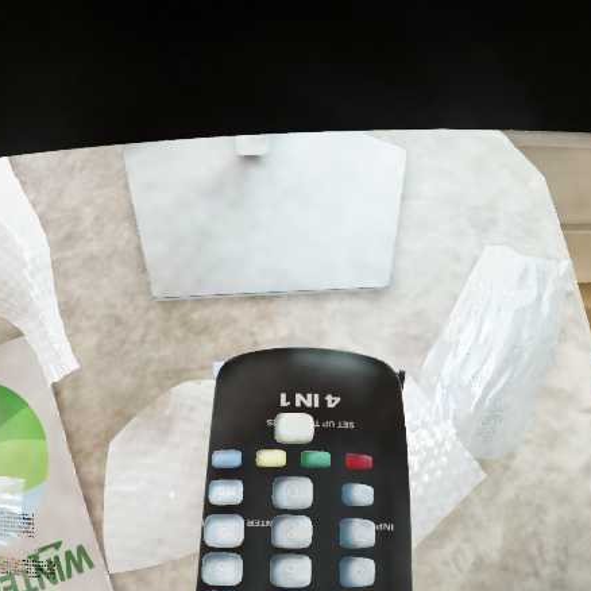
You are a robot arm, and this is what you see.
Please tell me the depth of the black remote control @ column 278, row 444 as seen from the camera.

Approximately 5.8 inches.

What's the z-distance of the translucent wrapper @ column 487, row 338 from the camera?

Approximately 17.6 inches.

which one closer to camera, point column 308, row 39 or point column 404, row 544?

Point column 404, row 544.

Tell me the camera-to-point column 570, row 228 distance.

Approximately 41.0 inches.

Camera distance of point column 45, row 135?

Approximately 16.2 inches.

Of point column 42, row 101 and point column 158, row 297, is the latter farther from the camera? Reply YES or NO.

YES.

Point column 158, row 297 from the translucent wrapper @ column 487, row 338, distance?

Approximately 9.0 inches.

